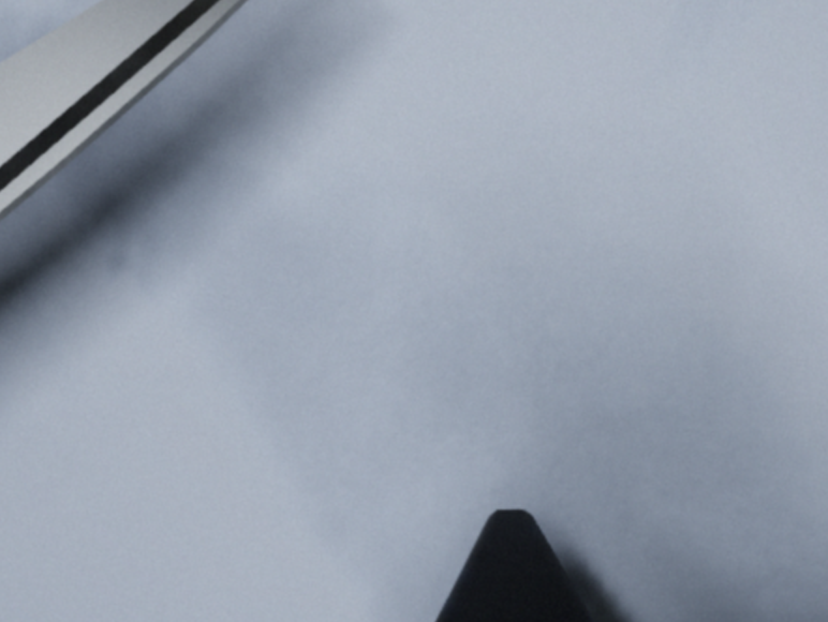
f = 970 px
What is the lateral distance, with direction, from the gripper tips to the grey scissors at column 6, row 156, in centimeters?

6.2cm to the left

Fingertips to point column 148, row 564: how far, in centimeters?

5.1cm

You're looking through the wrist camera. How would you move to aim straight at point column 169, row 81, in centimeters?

5.2cm to the left and 4.1cm up

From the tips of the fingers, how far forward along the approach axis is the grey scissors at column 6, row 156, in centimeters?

2.5cm

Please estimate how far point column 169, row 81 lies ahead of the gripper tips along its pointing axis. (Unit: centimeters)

5.8cm

